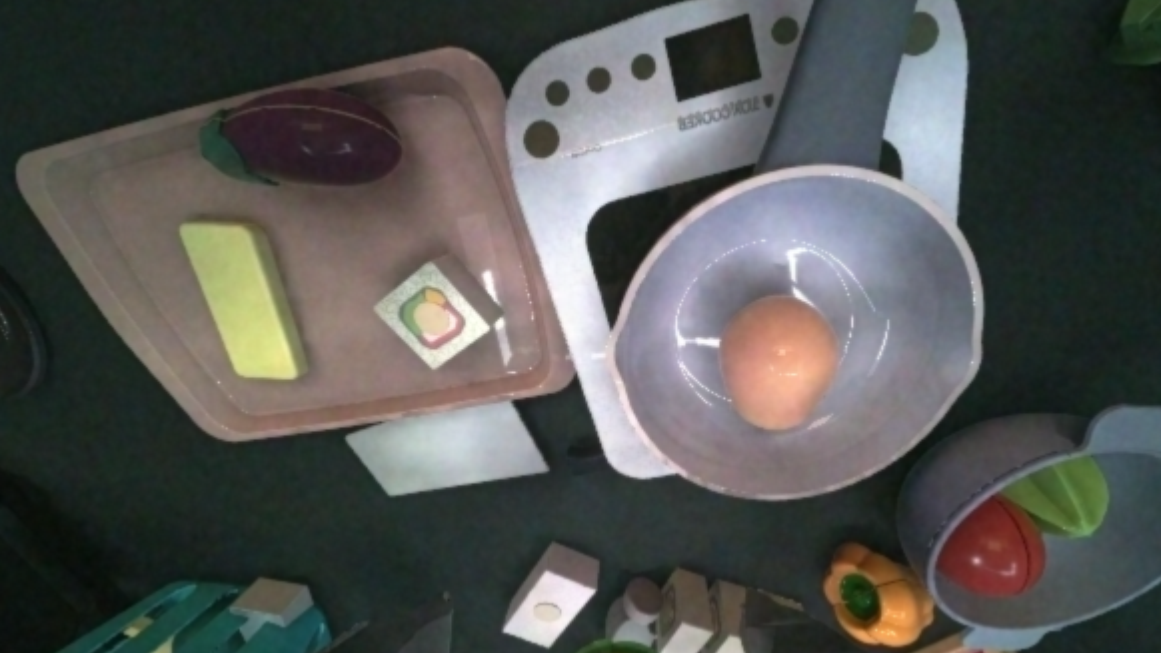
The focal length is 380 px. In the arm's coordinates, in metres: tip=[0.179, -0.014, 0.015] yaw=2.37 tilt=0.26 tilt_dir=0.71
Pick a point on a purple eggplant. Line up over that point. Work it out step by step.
Purple eggplant: pixel (322, 148)
Going straight down, the gripper lands at: (619, 389)
Offset right in the picture ≈ -0.103 m
Offset up in the picture ≈ 0.096 m
Picture right, in the arm's axes = (cos(yaw), sin(yaw)) = (cos(2.37), sin(2.37)) = (-0.717, 0.697)
Picture up, in the arm's axes = (-sin(yaw), cos(yaw)) = (-0.697, -0.717)
Move = offset right × picture right + offset up × picture up = -0.103 × (-0.717, 0.697) + 0.096 × (-0.697, -0.717) = (0.007, -0.141) m
Target = tip + move = (0.179, -0.014) + (0.007, -0.141) = (0.186, -0.155) m
Distance to move = √(0.007² + (-0.141)²) = 0.141 m
Lined up before the move (within 0.02 m)? 0.141 ≥ 0.02, so no
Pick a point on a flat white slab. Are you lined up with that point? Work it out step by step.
Flat white slab: pixel (394, 442)
Going straight down, the gripper lands at: (619, 389)
Offset right in the picture ≈ -0.133 m
Offset up in the picture ≈ -0.054 m
Picture right, in the arm's axes = (cos(yaw), sin(yaw)) = (cos(2.37), sin(2.37)) = (-0.717, 0.697)
Picture up, in the arm's axes = (-sin(yaw), cos(yaw)) = (-0.697, -0.717)
Move = offset right × picture right + offset up × picture up = -0.133 × (-0.717, 0.697) + (-0.054) × (-0.697, -0.717) = (0.133, -0.054) m
Target = tip + move = (0.179, -0.014) + (0.133, -0.054) = (0.312, -0.068) m
Distance to move = √(0.133² + (-0.054)²) = 0.144 m
Lined up (within 0.02 m)? 0.144 ≥ 0.02, so no
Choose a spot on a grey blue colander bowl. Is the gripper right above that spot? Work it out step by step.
Grey blue colander bowl: pixel (1156, 518)
Going straight down, the gripper lands at: (619, 389)
Offset right in the picture ≈ 0.264 m
Offset up in the picture ≈ -0.069 m
Picture right, in the arm's axes = (cos(yaw), sin(yaw)) = (cos(2.37), sin(2.37)) = (-0.717, 0.697)
Picture up, in the arm's axes = (-sin(yaw), cos(yaw)) = (-0.697, -0.717)
Move = offset right × picture right + offset up × picture up = 0.264 × (-0.717, 0.697) + (-0.069) × (-0.697, -0.717) = (-0.141, 0.233) m
Target = tip + move = (0.179, -0.014) + (-0.141, 0.233) = (0.038, 0.219) m
Distance to move = √((-0.141)² + 0.233²) = 0.272 m
Lined up (within 0.02 m)? 0.272 ≥ 0.02, so no
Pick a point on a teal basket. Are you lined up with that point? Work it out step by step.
Teal basket: pixel (182, 596)
Going straight down, the gripper lands at: (619, 389)
Offset right in the picture ≈ -0.329 m
Offset up in the picture ≈ -0.198 m
Picture right, in the arm's axes = (cos(yaw), sin(yaw)) = (cos(2.37), sin(2.37)) = (-0.717, 0.697)
Picture up, in the arm's axes = (-sin(yaw), cos(yaw)) = (-0.697, -0.717)
Move = offset right × picture right + offset up × picture up = -0.329 × (-0.717, 0.697) + (-0.198) × (-0.697, -0.717) = (0.374, -0.087) m
Target = tip + move = (0.179, -0.014) + (0.374, -0.087) = (0.553, -0.101) m
Distance to move = √(0.374² + (-0.087)²) = 0.384 m
Lined up (within 0.02 m)? 0.384 ≥ 0.02, so no
